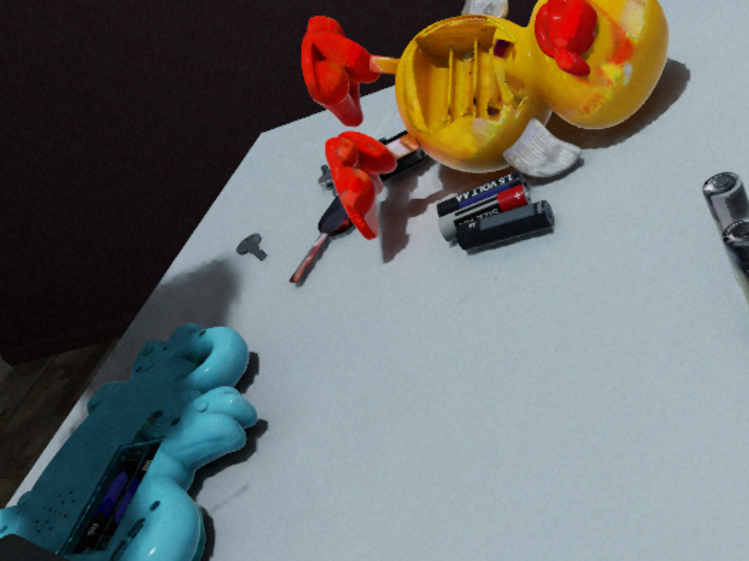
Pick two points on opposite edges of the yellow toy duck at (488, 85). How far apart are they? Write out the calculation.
True span ≈ 19.2 cm
Edges: (349, 126), (669, 33)
Apparent span = √((669 - 349)² + (126 - 33)²) = 333 px
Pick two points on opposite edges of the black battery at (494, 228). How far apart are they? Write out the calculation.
True span ≈ 5.1 cm
Edges: (457, 239), (552, 212)
Apparent span = √((552 - 457)² + (239 - 212)²) = 99 px
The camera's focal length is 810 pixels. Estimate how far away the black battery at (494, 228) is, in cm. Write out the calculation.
Depth = focal length × true span / apparent span = 810 × 5.1 / 99 = 41.7 cm
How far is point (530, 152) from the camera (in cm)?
43.2
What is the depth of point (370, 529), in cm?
31.4
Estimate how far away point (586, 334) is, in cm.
33.7
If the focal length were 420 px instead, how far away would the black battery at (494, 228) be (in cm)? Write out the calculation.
Depth = focal length × true span / apparent span = 420 × 5.1 / 99 = 21.6 cm
